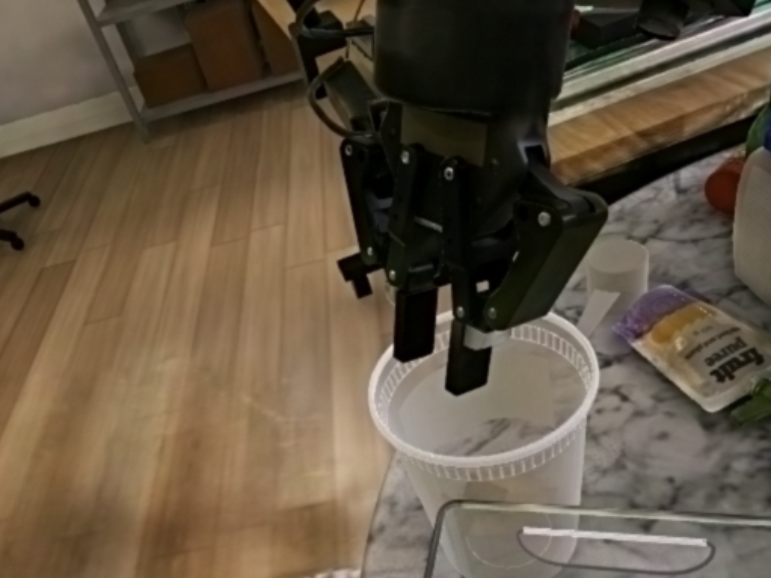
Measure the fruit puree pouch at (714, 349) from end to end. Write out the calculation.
Actual size ~ 11.0 cm
Edge pixels: (647, 291), (761, 389)
Apparent size = sqrt((761 - 647)**2 + (389 - 291)**2) = 150 px
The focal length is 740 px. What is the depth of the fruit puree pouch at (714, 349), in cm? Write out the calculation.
Depth = focal length * actual size / apparent size = 740 * 11.0 / 150 = 54.3 cm
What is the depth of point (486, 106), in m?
0.26
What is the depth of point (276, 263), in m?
2.25
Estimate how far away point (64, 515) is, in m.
1.69
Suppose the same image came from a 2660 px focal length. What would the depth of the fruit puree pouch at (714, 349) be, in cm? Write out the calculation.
Depth = focal length * actual size / apparent size = 2660 * 11.0 / 150 = 195.1 cm
